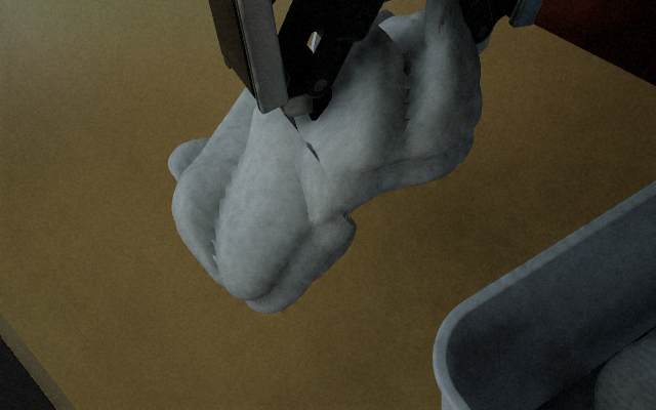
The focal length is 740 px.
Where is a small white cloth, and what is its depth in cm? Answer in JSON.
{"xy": [298, 196], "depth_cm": 28.7}
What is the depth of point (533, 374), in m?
0.36
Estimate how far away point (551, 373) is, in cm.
37.2
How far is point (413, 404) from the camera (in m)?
0.41
